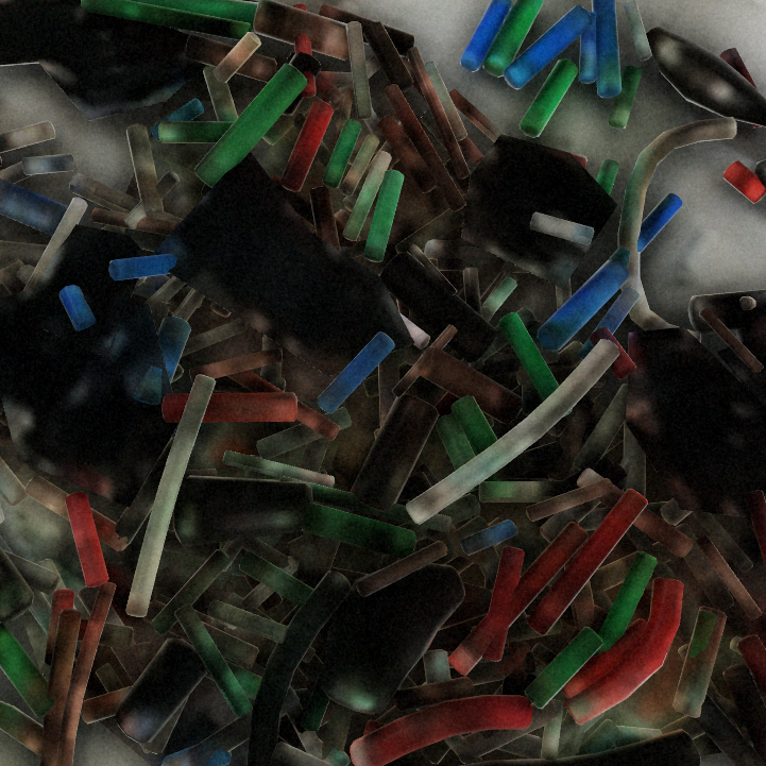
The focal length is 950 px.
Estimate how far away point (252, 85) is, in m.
0.16
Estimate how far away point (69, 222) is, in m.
0.15
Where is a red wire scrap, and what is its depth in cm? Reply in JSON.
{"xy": [503, 560], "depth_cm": 13.7}
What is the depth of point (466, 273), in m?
0.15
